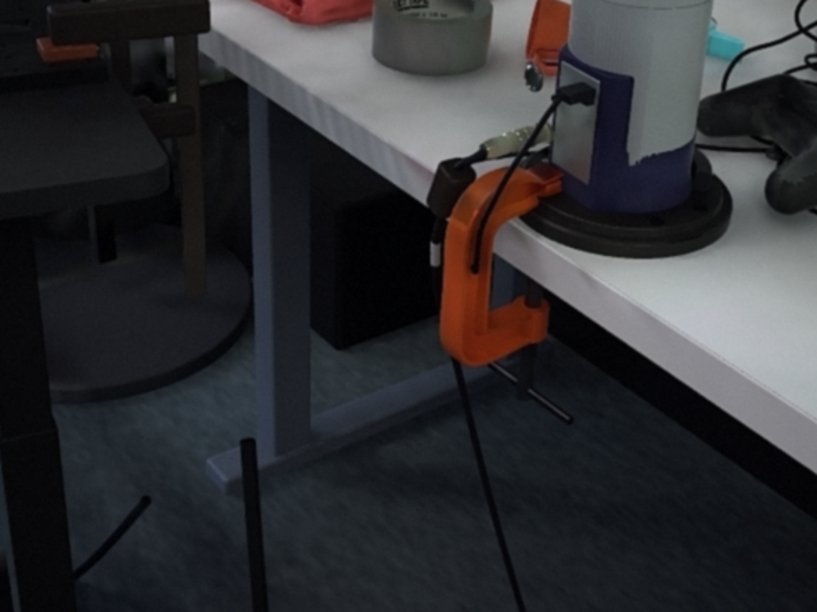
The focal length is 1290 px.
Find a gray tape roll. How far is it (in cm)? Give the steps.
Pixel: (435, 28)
Opposite edges: (372, 28), (491, 32)
Size in pixels = sqrt((491 - 372)^2 + (32 - 28)^2) = 119 px
True size ≈ 10.2 cm
Distance = focal length * true size / size in pixels = 1290 * 10.2 / 119 = 110.6 cm
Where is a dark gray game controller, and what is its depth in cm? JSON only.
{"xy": [760, 112], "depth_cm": 99.0}
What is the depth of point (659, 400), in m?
2.013
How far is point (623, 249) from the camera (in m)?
0.847
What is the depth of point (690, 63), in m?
0.831
